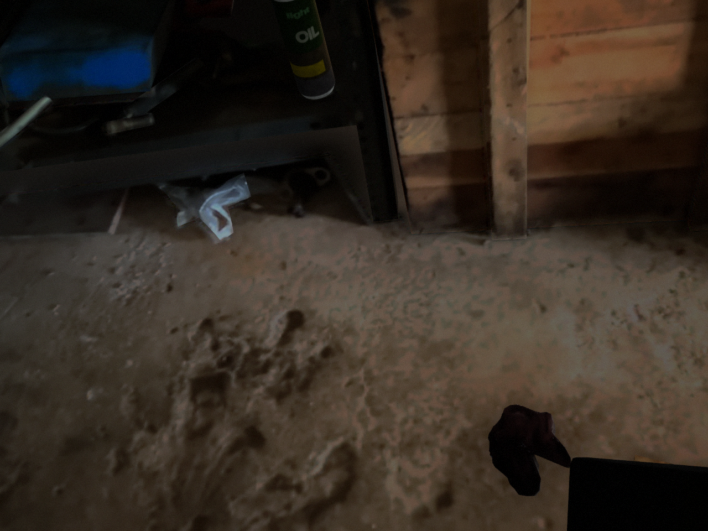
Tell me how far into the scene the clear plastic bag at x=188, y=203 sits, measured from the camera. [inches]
44.0
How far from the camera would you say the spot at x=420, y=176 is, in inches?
36.4
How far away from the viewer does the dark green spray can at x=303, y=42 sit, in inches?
33.8
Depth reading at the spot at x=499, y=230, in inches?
38.0
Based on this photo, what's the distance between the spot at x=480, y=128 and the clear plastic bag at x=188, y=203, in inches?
19.4
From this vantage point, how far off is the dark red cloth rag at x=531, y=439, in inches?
29.9
